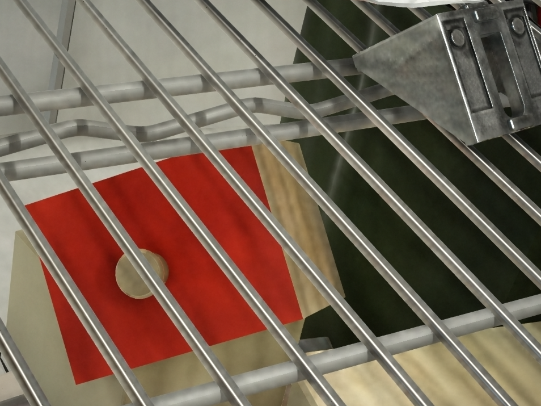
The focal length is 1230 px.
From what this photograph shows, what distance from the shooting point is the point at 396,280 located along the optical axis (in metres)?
0.306

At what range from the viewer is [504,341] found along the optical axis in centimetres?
62.7

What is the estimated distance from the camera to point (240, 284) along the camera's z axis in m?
0.290

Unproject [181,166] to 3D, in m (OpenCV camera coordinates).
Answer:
(-0.042, -0.017, 0.574)

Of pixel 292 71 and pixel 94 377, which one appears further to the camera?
pixel 94 377

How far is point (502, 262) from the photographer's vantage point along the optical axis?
0.634 m

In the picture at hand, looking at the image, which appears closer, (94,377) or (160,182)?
(160,182)

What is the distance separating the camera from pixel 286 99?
2.714 ft

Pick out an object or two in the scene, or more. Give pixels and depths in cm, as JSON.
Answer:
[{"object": "small grey metal bracket", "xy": [461, 65], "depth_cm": 36.0}]

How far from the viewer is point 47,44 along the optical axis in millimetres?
358

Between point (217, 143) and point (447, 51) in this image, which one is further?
point (217, 143)

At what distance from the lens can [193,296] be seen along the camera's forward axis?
0.573 m

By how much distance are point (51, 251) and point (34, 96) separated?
70 millimetres

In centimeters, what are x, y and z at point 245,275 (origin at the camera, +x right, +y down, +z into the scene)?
(-1.1, 3.3, 56.7)

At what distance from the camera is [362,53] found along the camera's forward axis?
38.4cm

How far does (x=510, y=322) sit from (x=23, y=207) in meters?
0.122

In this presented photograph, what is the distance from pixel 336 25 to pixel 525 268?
12.3cm

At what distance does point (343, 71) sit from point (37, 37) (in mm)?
1106
